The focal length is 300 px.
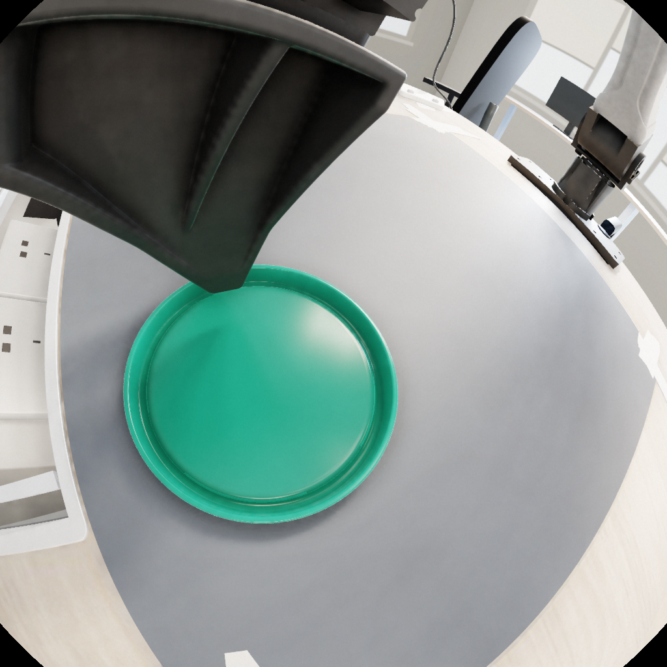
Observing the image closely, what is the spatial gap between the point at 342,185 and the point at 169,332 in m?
0.136

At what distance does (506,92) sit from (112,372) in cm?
147.5

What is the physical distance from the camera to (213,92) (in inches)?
1.50

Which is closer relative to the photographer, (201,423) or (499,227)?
(201,423)

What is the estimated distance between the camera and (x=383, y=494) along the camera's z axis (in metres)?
0.089

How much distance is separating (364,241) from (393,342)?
5.8 centimetres

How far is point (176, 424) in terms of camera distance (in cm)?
8.3

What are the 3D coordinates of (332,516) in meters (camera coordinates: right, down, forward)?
(0.000, 0.056, 0.082)

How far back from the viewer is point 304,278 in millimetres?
118

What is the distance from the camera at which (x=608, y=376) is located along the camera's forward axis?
5.74 inches

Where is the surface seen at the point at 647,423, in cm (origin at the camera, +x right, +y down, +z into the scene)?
(23.9, 6.8, 13.6)

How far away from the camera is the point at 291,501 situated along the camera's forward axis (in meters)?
0.081

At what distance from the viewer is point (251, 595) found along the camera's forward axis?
6.4 cm

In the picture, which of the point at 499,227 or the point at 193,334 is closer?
the point at 193,334

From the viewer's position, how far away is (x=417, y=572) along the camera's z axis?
0.248 feet

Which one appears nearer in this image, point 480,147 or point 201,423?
point 201,423

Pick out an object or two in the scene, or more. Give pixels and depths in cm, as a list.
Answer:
- round green tray [290, 376]: 10.0 cm

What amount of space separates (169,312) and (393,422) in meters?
0.088
